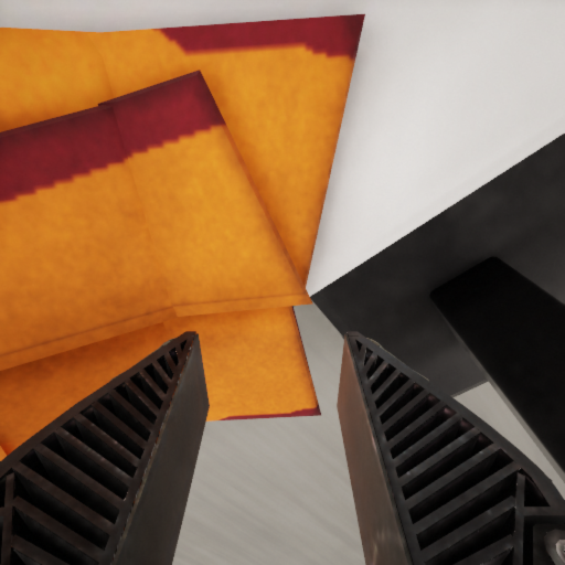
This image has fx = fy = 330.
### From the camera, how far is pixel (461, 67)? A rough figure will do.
Pixel (461, 67) sits 10 cm from the camera.

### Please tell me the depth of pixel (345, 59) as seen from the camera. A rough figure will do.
From the lens, pixel (345, 59) is about 9 cm away.

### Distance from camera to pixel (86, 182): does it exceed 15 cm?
no

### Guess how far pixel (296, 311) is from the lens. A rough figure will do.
In camera coordinates, pixel (296, 311) has a depth of 105 cm.

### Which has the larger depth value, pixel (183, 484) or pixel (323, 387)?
Of pixel (183, 484) and pixel (323, 387), the more distant from the viewpoint is pixel (323, 387).

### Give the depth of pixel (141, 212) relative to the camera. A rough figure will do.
The camera is separated from pixel (141, 212) by 10 cm.

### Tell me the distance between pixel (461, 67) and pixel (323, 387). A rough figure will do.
Pixel (323, 387) lies at a distance from pixel (461, 67) of about 120 cm.

